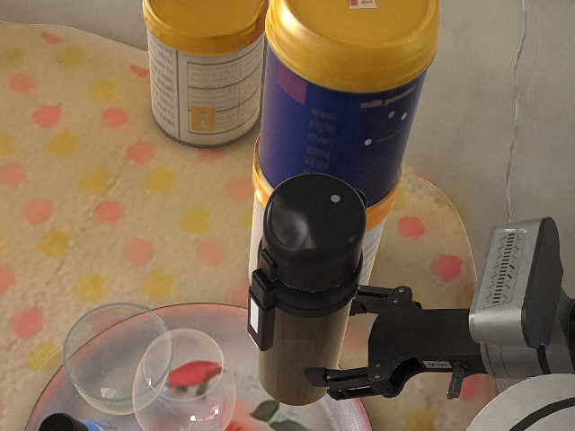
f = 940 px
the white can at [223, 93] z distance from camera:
101.6 cm
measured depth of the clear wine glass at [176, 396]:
80.0 cm
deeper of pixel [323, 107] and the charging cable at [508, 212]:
the charging cable at [508, 212]
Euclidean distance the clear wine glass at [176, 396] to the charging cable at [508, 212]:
38.0 cm
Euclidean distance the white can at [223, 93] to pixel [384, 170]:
30.2 cm
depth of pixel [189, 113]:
103.9 cm
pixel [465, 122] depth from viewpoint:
106.4 cm
